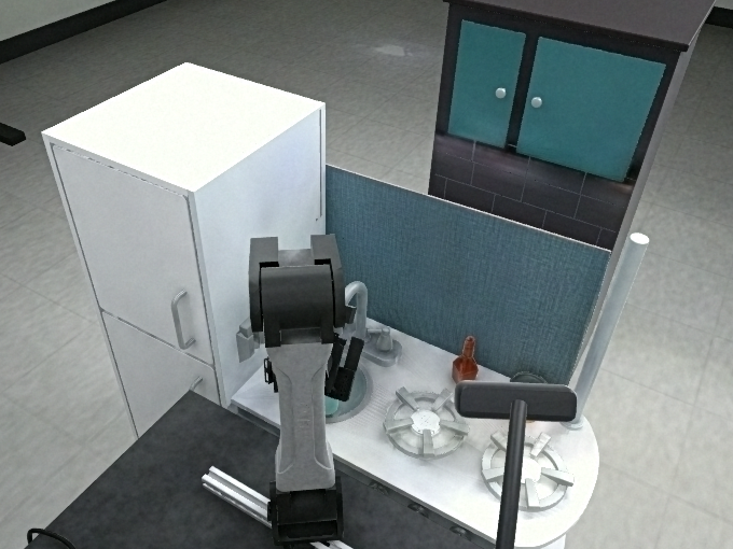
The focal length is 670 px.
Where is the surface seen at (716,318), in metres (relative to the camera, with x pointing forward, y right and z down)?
(2.038, 1.048, 0.131)

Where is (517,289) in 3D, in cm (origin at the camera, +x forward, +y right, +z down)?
(105.3, 23.6, 2.3)

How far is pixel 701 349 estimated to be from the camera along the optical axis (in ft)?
6.344

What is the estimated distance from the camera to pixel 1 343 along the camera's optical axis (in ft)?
6.058

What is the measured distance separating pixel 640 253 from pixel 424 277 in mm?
376

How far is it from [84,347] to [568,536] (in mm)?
1333

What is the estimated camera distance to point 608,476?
5.236 feet

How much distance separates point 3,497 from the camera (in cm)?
148.7

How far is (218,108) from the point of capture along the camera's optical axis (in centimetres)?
101.8

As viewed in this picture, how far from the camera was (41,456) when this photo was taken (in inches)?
61.92

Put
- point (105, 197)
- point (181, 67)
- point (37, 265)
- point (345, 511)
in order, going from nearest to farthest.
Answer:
point (345, 511)
point (105, 197)
point (181, 67)
point (37, 265)

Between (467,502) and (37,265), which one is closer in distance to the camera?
(467,502)

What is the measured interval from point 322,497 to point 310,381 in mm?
165

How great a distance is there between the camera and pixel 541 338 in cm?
108.3

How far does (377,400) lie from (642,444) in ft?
2.917

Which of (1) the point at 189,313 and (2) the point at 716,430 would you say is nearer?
(1) the point at 189,313

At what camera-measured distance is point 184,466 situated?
0.872m

